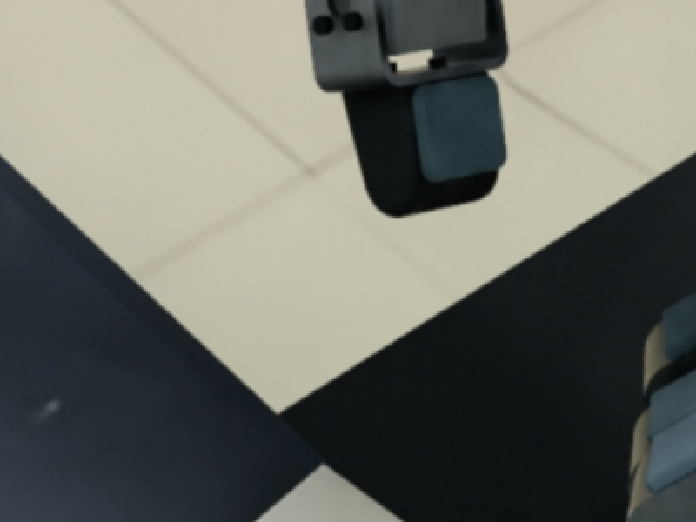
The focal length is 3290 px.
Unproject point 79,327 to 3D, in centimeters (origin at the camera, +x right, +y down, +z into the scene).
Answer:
(-5.4, 1.3, 66.0)

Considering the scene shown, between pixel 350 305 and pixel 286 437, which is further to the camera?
pixel 350 305

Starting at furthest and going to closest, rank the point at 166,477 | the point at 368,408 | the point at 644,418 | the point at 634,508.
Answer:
the point at 368,408
the point at 166,477
the point at 644,418
the point at 634,508

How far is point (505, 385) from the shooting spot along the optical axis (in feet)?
3.946

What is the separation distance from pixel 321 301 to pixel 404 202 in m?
1.132

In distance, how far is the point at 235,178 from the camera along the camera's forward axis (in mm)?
1820

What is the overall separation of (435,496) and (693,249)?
158 mm

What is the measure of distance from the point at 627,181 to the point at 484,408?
653mm

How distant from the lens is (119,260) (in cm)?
177.5

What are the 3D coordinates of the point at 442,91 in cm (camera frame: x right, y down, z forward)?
(1.8, -3.2, 62.8)

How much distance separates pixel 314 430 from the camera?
1.184m

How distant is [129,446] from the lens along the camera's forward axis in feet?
2.102

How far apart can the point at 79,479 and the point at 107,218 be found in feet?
3.822

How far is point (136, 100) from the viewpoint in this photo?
73.09 inches

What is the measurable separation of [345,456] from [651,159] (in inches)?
27.61

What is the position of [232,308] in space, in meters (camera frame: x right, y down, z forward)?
(-0.062, 0.026, 1.756)

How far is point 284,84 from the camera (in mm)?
1871

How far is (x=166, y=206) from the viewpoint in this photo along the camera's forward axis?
1803 millimetres

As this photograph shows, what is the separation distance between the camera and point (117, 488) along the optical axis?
63.4 centimetres

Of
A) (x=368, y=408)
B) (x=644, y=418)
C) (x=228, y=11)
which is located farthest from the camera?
(x=228, y=11)

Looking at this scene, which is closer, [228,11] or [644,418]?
[644,418]

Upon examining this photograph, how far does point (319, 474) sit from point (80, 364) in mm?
55

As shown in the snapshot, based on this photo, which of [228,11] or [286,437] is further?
[228,11]
